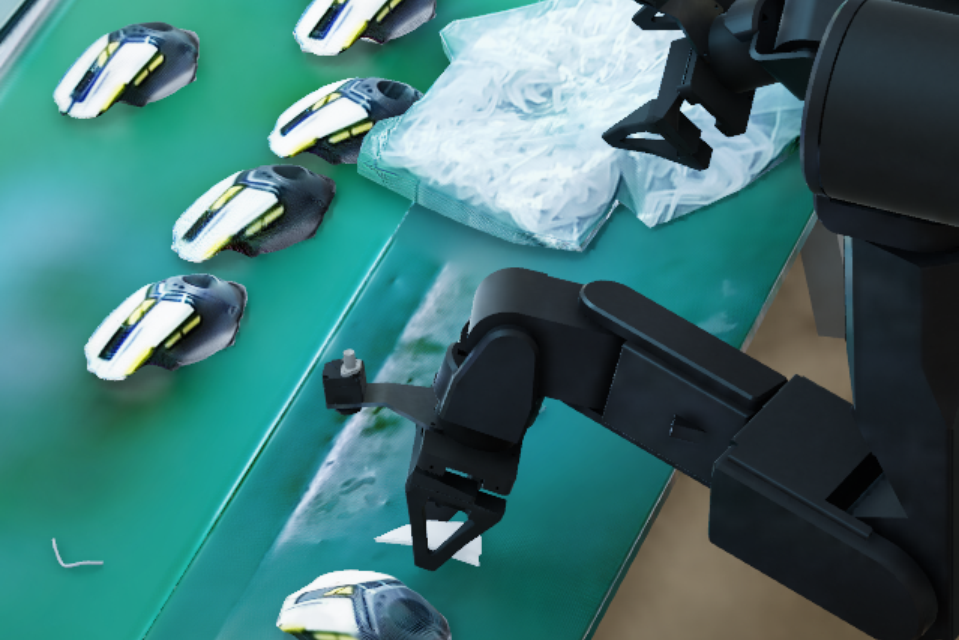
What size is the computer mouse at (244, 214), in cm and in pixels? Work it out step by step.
Actual size ≈ 12.4 cm
Edge pixels: (172, 234), (336, 190)
Size in pixels = sqrt((336 - 172)^2 + (234 - 190)^2) = 170 px
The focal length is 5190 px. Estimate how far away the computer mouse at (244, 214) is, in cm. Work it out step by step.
Distance from the camera = focal length * actual size / size in pixels = 5190 * 12.4 / 170 = 378.6 cm
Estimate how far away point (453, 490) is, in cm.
339.3
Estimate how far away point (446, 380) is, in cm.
338.5
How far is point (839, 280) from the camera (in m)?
4.691
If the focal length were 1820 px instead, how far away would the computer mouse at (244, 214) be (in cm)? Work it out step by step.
Distance from the camera = focal length * actual size / size in pixels = 1820 * 12.4 / 170 = 132.8 cm
